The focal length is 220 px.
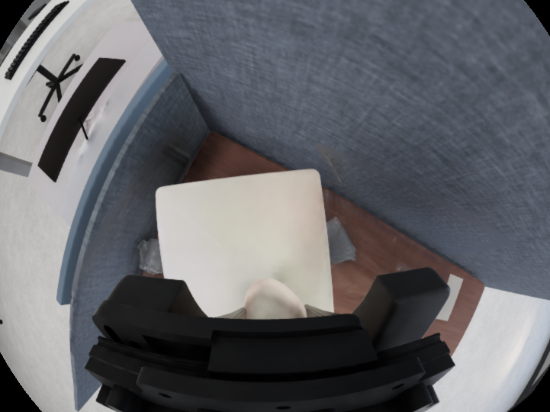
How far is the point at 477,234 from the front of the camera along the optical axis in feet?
0.526

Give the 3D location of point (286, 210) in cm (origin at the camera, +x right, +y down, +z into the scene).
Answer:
(0.9, 0.3, 17.8)

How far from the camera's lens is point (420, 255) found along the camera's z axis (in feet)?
0.903

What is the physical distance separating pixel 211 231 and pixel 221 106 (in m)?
0.133

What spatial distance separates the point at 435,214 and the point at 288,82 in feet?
0.631

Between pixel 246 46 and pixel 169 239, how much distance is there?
160 millimetres

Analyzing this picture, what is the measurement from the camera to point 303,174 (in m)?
0.181

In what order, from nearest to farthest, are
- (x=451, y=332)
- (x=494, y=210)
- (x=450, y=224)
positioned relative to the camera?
(x=494, y=210), (x=450, y=224), (x=451, y=332)

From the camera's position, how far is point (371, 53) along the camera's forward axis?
73 mm

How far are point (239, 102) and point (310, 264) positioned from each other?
15.8cm

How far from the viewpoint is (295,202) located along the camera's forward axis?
17.9cm

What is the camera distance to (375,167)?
175 mm

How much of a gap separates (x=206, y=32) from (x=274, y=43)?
5.0 cm

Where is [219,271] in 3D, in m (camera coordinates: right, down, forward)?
(-0.046, 0.055, 0.172)

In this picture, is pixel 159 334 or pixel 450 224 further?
pixel 450 224

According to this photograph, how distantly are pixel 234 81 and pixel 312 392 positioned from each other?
0.605ft

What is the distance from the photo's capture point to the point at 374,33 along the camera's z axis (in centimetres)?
6.2

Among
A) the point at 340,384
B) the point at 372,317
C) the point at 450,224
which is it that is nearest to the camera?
the point at 340,384

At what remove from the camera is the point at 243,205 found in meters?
0.178

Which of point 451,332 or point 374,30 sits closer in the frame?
point 374,30

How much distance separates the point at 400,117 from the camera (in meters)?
0.102

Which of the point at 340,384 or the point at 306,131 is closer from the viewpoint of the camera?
the point at 340,384

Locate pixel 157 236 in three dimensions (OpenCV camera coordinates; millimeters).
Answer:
(-164, 44, 273)
